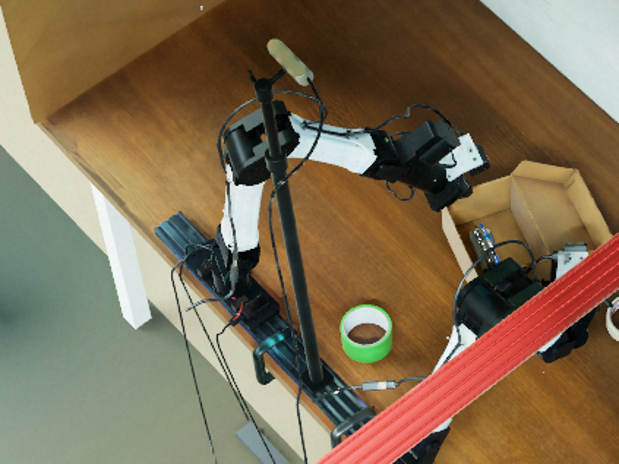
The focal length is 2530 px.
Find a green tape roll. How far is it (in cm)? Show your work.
Pixel: (354, 353)
Edges: (367, 304), (367, 363)
Size in the image = 363 − 304 = 59 px
True size ≈ 10.2 cm
Distance = focal length × true size / size in the image = 2530 × 10.2 / 59 = 437.4 cm
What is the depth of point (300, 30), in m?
4.884
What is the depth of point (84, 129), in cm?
479.4
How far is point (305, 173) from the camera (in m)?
4.687
